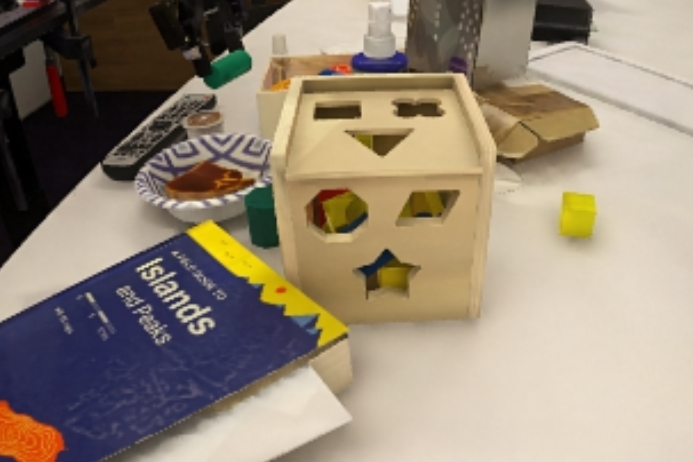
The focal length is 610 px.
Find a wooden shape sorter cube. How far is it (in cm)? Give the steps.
Position in the image: (444, 296)
Opposite edges: (383, 73), (383, 322)
Size in pixels = 322 - 73 = 249 px
Actual size ≈ 19.6 cm
Distance = focal length · actual size / size in pixels = 610 · 19.6 / 249 = 48.0 cm
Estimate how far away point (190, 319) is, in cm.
37.8
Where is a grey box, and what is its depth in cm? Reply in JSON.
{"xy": [486, 17], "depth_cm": 62.9}
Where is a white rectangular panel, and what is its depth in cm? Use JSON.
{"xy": [582, 72], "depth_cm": 89.9}
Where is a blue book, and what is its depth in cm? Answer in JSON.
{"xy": [184, 309], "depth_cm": 38.6}
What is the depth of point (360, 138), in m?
0.467
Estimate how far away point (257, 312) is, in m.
0.386
